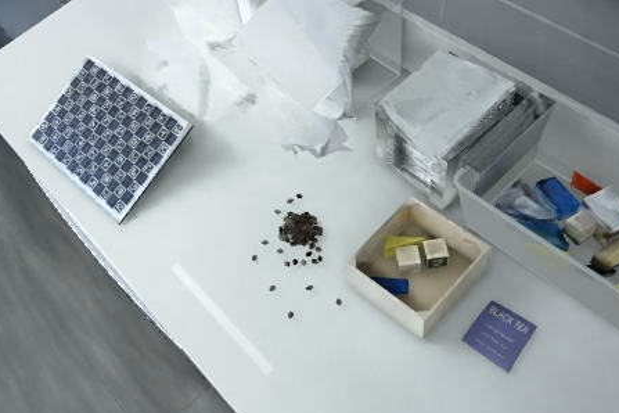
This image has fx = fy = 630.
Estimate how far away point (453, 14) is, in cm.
91.9
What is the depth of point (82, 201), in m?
1.078
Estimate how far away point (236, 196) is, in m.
1.016
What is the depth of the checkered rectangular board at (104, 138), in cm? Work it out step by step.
True size ≈ 20.2 cm
Endpoints: (72, 182), (141, 90)
Size in the image = √((141 − 72)² + (182 − 90)²) = 115 px
Distance = focal length × true size ÷ size in the image = 630 × 20.2 ÷ 115 = 110.7 cm
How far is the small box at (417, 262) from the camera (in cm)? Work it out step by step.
True size ≈ 15.2 cm
Endpoints: (382, 310), (450, 220)
Size in the image = √((450 − 382)² + (310 − 220)²) = 113 px
Distance = focal length × true size ÷ size in the image = 630 × 15.2 ÷ 113 = 84.7 cm
